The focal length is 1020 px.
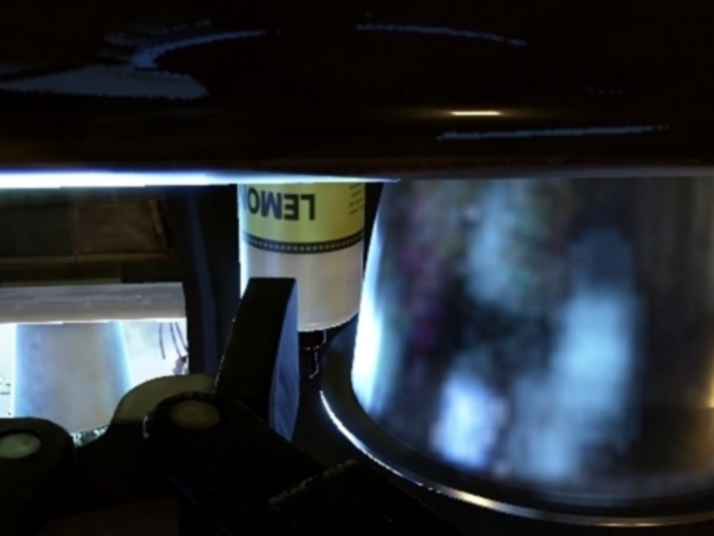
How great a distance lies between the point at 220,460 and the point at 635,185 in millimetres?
73

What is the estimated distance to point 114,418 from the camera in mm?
121

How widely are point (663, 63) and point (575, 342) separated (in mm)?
68

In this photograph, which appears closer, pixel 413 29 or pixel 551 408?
pixel 413 29

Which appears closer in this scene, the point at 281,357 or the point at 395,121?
the point at 395,121

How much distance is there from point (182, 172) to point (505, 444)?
3.23 inches

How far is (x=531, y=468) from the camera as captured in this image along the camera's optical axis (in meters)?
0.153

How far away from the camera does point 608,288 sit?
5.69 inches

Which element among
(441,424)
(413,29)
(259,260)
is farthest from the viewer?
(259,260)

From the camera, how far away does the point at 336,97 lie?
0.083 meters

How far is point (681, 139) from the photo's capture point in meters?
0.091

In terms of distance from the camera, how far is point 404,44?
81 millimetres

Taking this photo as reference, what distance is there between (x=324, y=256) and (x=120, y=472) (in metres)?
0.369

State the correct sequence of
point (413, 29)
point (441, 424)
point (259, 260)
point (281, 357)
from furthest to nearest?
point (259, 260) > point (441, 424) > point (281, 357) > point (413, 29)

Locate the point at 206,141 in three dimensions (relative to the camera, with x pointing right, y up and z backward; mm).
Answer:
(-13, 11, -85)

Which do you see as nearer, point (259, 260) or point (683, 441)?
point (683, 441)

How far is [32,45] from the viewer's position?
3.06 inches

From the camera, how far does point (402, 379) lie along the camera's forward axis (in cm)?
16.4

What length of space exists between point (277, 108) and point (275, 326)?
0.057m

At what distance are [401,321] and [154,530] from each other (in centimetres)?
6.4

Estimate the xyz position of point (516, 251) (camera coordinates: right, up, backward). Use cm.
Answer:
(2.3, 0.2, -14.7)

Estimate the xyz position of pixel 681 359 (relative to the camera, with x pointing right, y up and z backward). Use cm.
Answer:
(4.7, -1.3, -14.7)

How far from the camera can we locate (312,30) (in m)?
0.080
